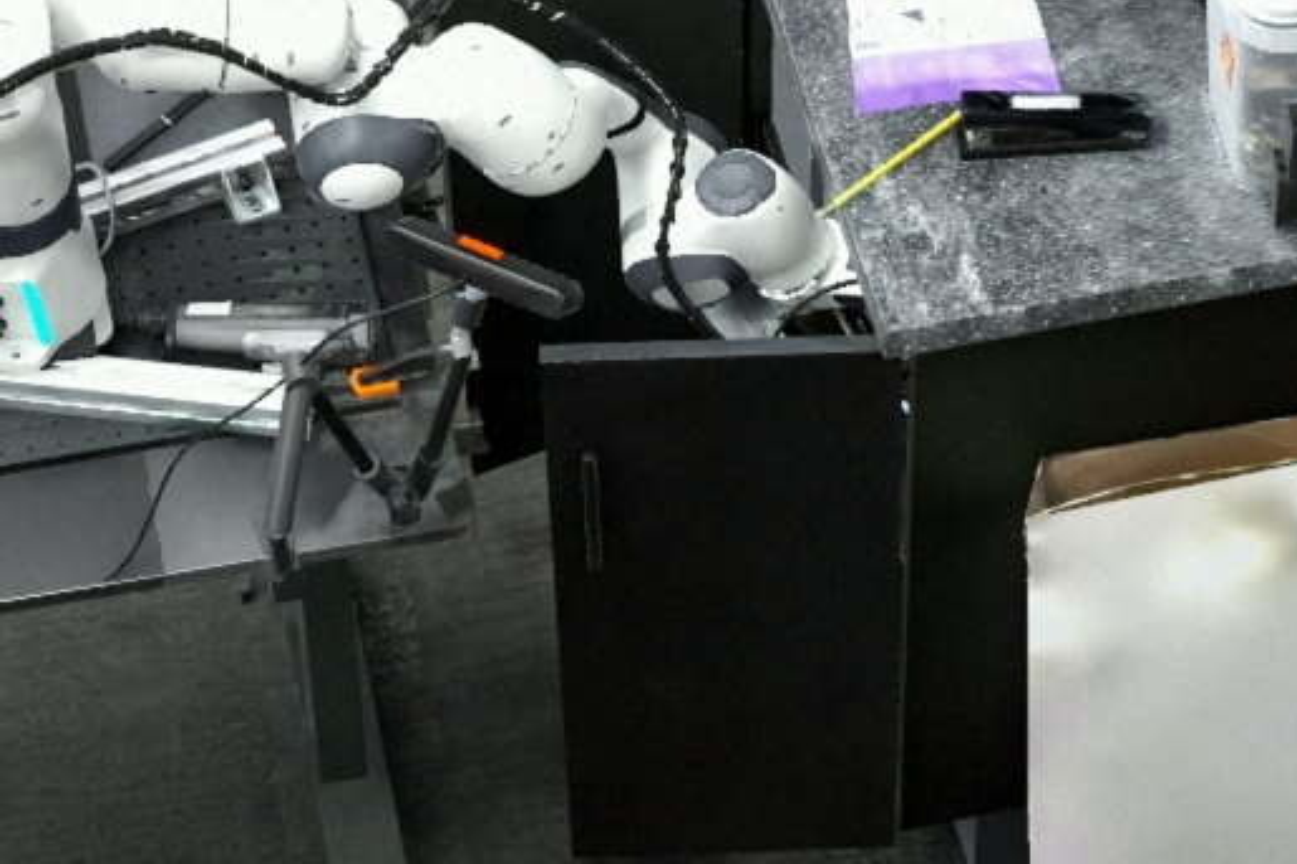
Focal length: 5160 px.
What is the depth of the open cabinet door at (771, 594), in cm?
464.6
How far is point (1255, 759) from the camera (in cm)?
475.9
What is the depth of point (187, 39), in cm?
417.5
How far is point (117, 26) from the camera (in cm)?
418.4
